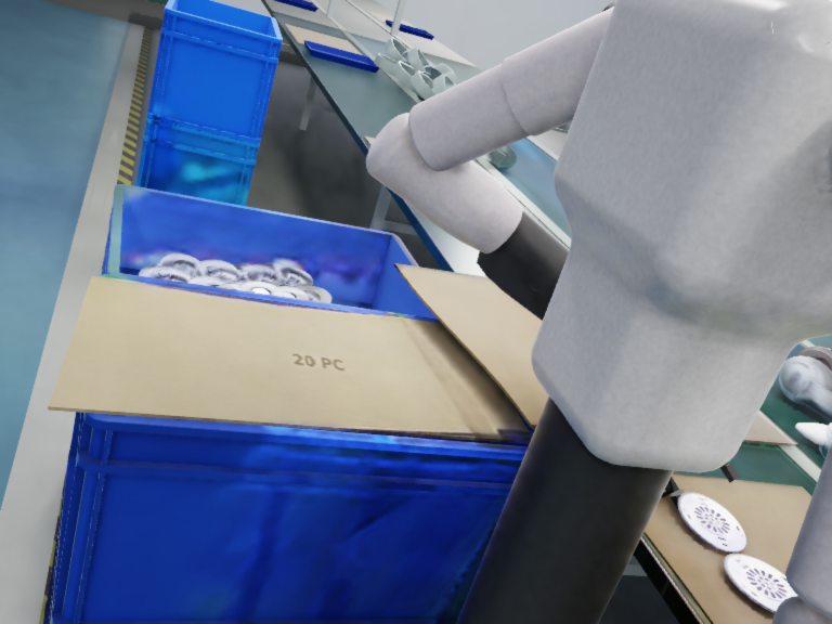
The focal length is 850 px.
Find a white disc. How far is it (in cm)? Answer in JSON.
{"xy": [716, 532], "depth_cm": 99.7}
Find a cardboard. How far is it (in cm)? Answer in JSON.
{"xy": [130, 336], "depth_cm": 113.2}
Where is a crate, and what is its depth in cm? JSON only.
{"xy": [225, 64], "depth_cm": 234.0}
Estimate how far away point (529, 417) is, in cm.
114.3
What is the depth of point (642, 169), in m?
0.63
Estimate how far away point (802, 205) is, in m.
0.56
